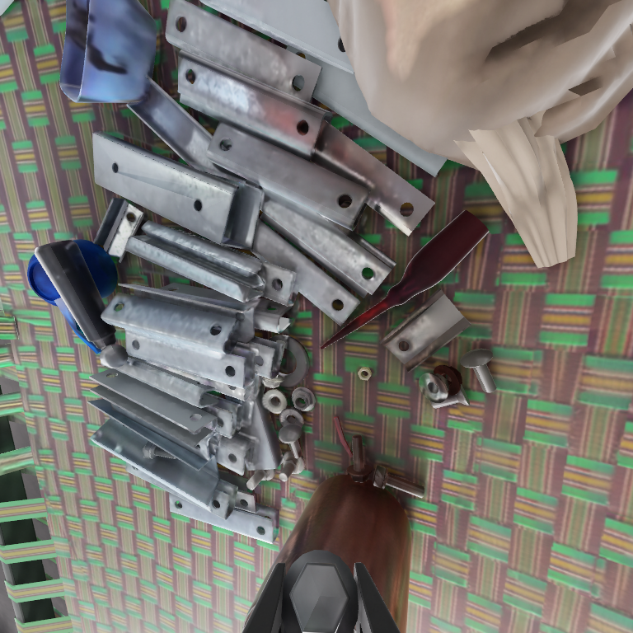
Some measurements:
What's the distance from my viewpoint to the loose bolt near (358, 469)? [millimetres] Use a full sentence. Seen from the camera, the loose bolt near (358, 469) lies at a depth of 302 millimetres.
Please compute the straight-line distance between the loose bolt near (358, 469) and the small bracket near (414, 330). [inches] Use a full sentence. distance from the loose bolt near (358, 469) to the small bracket near (414, 330) is roughly 5.9 inches
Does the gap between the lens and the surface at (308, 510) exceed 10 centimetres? yes
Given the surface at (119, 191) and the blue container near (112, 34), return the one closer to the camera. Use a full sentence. From the camera's viewpoint, the closer of the surface at (119, 191) and the blue container near (112, 34) is the blue container near (112, 34).
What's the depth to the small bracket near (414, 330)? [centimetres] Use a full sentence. The small bracket near (414, 330) sits 26.9 centimetres from the camera.
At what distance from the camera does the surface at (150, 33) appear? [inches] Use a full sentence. The surface at (150, 33) sits 10.6 inches from the camera.
